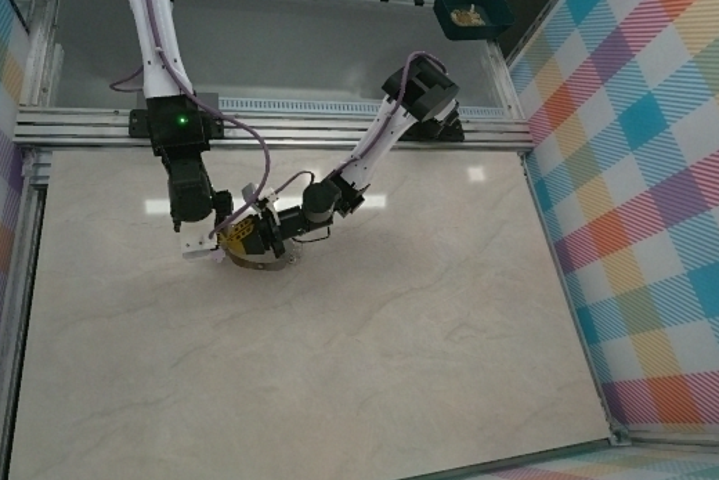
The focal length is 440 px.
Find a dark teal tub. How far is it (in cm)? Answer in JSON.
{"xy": [486, 2], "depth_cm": 138.0}
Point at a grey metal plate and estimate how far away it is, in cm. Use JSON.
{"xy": [237, 260], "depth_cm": 82.1}
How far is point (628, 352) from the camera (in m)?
0.939
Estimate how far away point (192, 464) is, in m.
0.733
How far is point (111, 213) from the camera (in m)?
0.874
